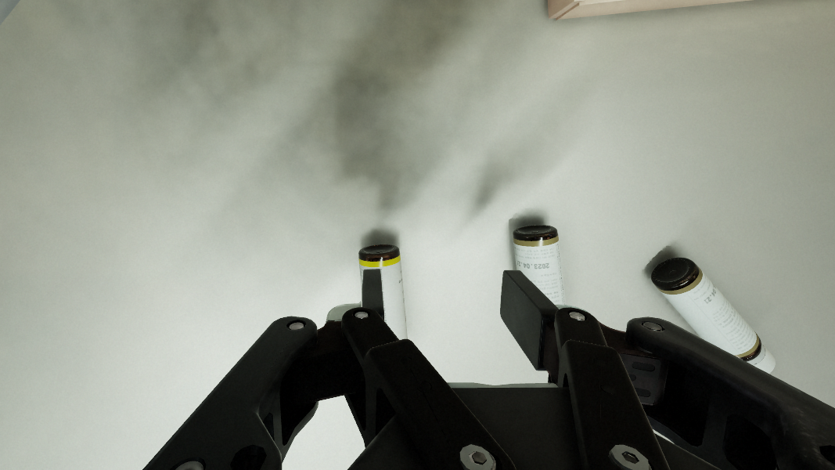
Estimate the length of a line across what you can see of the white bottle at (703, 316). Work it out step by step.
True span ≈ 2.4 cm
Endpoints: (692, 327), (725, 298)
Apparent span = √((725 - 692)² + (327 - 298)²) = 44 px
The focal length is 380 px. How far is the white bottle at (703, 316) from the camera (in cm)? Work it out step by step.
Depth = focal length × true span / apparent span = 380 × 2.4 / 44 = 20.7 cm
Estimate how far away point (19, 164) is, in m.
0.221
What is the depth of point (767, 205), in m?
0.230
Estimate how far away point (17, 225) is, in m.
0.225
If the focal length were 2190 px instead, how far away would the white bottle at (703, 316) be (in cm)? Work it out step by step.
Depth = focal length × true span / apparent span = 2190 × 2.4 / 44 = 119.5 cm
